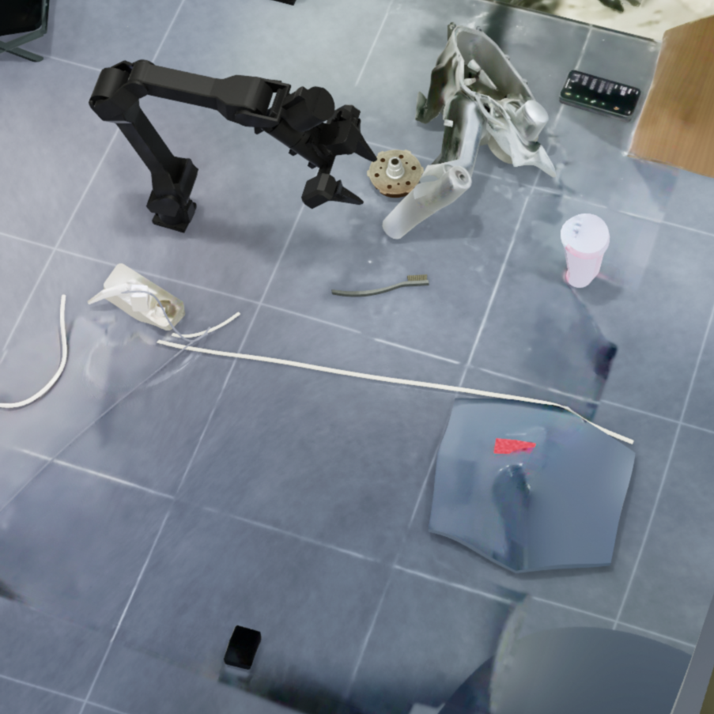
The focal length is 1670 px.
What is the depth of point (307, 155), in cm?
274.1
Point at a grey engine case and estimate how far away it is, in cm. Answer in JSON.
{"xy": [470, 75], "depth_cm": 315.7}
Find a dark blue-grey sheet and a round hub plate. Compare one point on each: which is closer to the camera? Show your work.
Dark blue-grey sheet: at (548, 493), depth ≈ 272.9 cm
Round hub plate: at (399, 177), depth ≈ 307.7 cm
Compare the depths: 272.9 < 307.7
Closer to the camera: dark blue-grey sheet
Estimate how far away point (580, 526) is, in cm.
272.1
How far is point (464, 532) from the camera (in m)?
2.727
